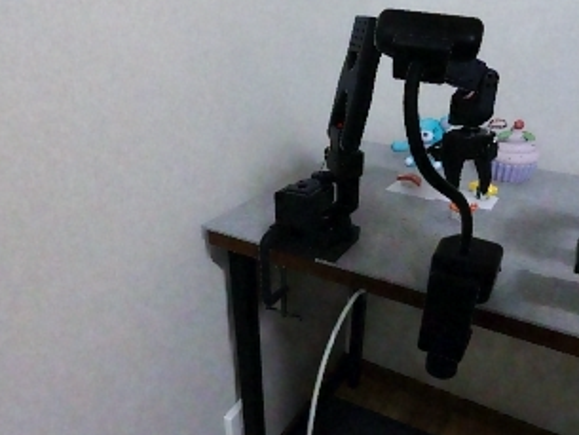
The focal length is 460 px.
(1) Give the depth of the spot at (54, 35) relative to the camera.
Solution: 18.5in
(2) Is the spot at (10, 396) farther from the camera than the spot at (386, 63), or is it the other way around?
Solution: the spot at (386, 63)
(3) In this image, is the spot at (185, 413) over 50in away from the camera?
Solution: no
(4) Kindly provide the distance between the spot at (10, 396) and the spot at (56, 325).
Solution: 3.3in
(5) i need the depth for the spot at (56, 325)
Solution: 20.2in
